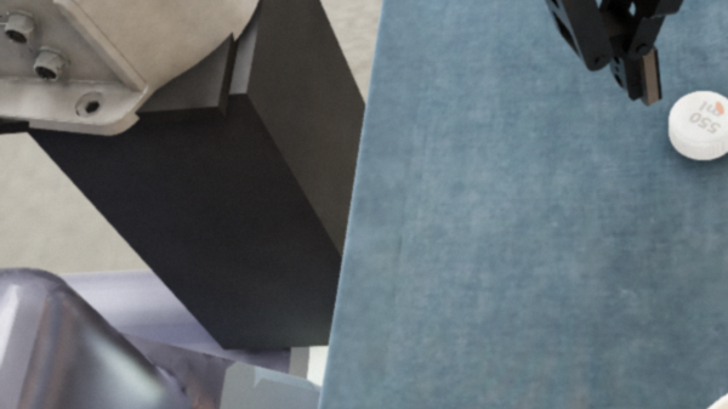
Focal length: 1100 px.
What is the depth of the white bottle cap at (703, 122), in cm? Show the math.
Physical span ≈ 3.3 cm
Endpoints: (703, 91), (703, 159)
Apparent span = 159 - 91 = 68 px
Depth = focal length × physical span / apparent span = 1100 × 3.3 / 68 = 53.4 cm
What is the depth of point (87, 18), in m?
0.546
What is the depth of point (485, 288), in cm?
50.3
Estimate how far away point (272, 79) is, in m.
0.638
